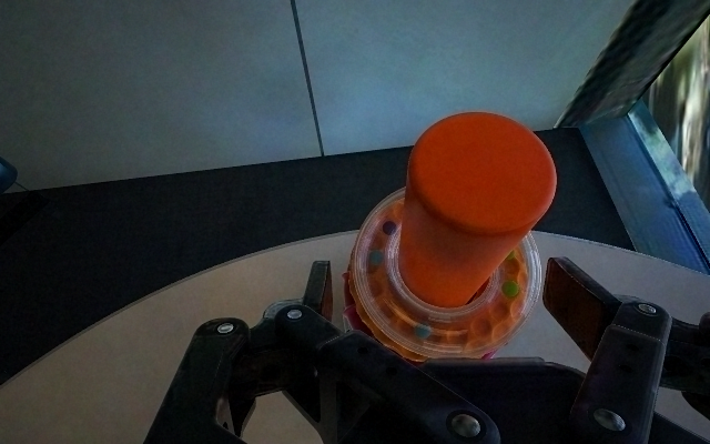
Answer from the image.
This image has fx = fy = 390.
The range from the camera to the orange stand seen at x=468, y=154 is 109 mm.
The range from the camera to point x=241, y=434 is 103 mm.
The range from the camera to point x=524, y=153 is 108 mm.
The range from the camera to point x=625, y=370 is 83 mm.
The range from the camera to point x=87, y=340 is 284 mm.
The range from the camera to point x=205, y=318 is 288 mm.
